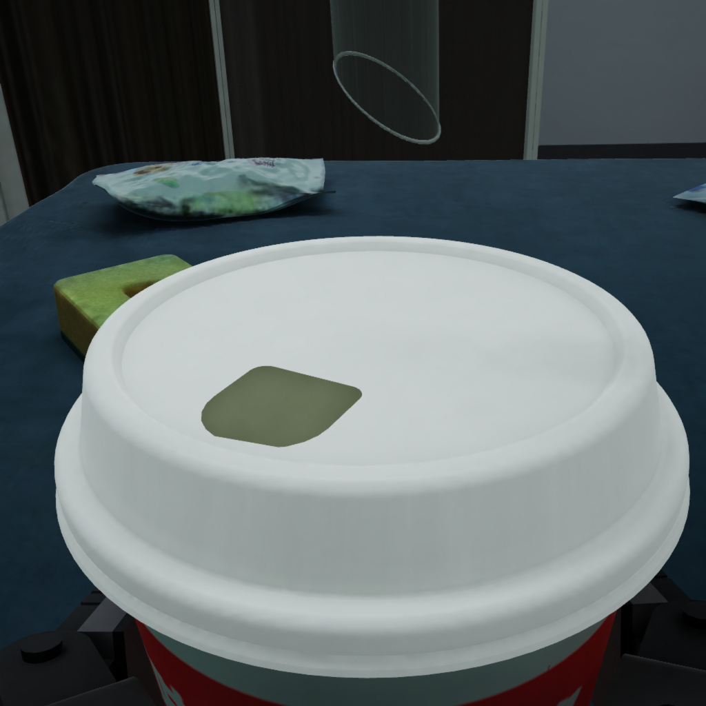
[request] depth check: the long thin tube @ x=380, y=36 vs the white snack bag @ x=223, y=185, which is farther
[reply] The white snack bag
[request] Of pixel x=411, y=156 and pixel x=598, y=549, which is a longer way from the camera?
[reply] Pixel x=411, y=156
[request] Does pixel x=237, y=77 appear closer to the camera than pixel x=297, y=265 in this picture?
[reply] No
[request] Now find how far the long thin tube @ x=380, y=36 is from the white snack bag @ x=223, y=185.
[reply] 21.5 inches
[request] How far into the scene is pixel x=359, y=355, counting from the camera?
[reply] 3.7 inches
